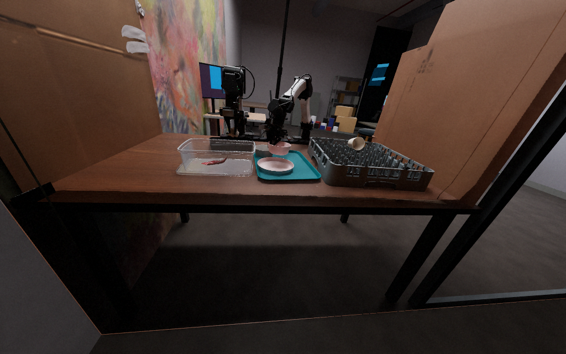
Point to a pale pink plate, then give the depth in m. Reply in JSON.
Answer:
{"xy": [282, 168], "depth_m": 0.875}

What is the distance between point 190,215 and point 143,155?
878mm

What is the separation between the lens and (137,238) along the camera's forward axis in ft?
3.390

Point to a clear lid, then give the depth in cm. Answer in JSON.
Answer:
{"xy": [180, 169], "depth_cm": 75.7}

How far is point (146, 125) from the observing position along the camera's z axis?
1059 millimetres

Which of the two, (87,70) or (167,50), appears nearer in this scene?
(87,70)

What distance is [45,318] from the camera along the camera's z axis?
0.588 meters

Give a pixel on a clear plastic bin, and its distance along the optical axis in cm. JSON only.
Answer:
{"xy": [243, 154], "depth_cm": 73.9}

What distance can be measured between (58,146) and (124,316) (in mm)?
823

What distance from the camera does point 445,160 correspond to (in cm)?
84.4

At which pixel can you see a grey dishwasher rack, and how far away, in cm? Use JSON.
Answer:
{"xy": [334, 171], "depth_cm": 74.3}

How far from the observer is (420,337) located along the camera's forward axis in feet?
3.039

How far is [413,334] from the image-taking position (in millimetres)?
934

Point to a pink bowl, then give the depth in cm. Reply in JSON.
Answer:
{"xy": [283, 148], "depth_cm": 82.6}

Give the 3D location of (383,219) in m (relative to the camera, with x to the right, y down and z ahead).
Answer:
(1.076, 0.451, 1.836)

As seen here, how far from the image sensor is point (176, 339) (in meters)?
0.823

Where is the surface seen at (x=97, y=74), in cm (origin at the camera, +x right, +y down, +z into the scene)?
(-78.8, -43.6, 73.1)

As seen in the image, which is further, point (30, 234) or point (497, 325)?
point (497, 325)

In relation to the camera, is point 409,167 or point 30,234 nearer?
point 30,234

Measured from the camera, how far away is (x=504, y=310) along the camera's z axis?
3.621 feet

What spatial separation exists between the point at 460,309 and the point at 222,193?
5.272 ft

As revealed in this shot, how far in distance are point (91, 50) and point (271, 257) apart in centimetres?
143.1
